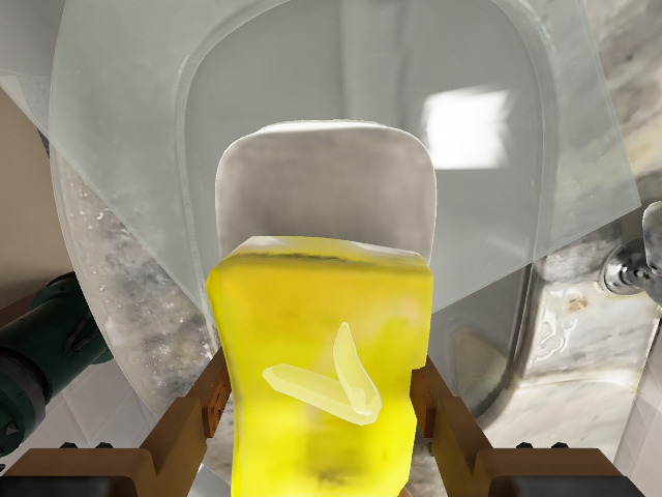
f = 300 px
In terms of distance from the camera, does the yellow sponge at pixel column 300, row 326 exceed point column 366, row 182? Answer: nope
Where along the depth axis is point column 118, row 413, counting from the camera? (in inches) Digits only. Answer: 46
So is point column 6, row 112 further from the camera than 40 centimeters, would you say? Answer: yep
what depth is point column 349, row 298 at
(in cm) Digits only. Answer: 10
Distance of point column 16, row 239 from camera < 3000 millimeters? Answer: yep
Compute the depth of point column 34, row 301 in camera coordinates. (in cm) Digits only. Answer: 42
